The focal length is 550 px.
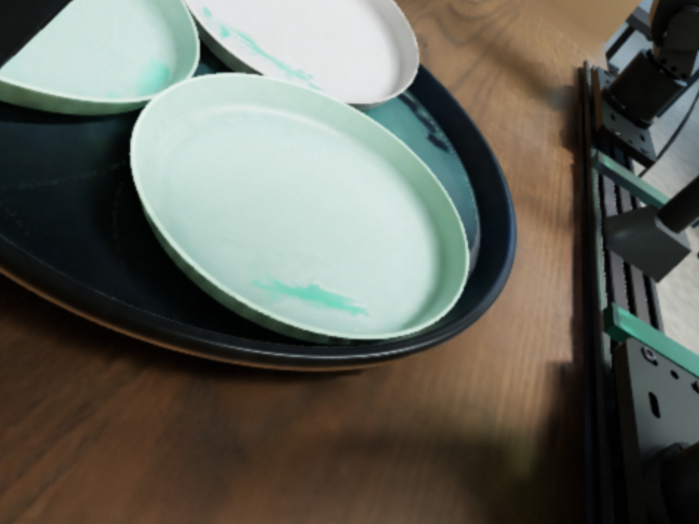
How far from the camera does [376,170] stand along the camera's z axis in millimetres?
359

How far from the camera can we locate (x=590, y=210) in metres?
0.454

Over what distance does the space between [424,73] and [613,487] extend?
33.9 cm

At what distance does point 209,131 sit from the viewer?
1.015ft

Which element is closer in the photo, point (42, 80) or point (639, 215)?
point (42, 80)

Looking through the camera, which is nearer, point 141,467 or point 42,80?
point 141,467

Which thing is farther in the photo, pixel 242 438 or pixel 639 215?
pixel 639 215

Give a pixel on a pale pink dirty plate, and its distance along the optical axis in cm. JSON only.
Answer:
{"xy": [359, 49], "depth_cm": 43.0}

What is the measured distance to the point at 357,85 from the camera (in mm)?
407

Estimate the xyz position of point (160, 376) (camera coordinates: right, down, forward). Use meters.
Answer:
(-0.071, 0.044, 0.217)

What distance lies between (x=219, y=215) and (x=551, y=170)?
0.349 metres

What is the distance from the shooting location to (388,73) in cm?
43.3

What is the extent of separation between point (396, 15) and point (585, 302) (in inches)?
10.99

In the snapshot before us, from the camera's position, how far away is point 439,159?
41.2 cm

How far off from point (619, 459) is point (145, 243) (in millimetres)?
258

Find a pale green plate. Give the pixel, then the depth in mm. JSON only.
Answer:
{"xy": [256, 190], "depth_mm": 295}

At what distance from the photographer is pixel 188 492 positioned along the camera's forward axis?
0.640 feet

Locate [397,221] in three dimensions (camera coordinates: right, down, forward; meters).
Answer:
(0.030, -0.025, 0.333)

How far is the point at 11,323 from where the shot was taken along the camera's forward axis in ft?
0.677
